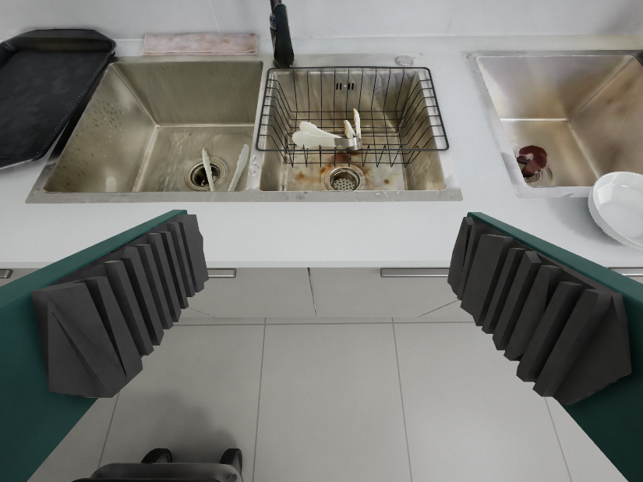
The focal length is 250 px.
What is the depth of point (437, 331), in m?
1.159
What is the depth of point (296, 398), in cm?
105.3
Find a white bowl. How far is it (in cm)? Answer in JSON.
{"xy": [627, 213], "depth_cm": 41.5}
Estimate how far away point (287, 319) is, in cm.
118.3
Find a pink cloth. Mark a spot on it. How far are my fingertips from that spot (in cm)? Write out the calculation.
Where the fingertips would meet: pixel (326, 248), depth ~ 8.1 cm
Pink cloth: pixel (176, 47), depth ~ 60.9 cm
Ahead = object depth - fingertip depth = 60.9 - 8.1 = 52.8 cm
Right of the fingertips ~ -35.5 cm
Down from the fingertips ~ -48.6 cm
Distance = sqrt(ahead**2 + right**2 + down**2) = sqrt(52.8**2 + (-35.5)**2 + (-48.6)**2) = 80.1 cm
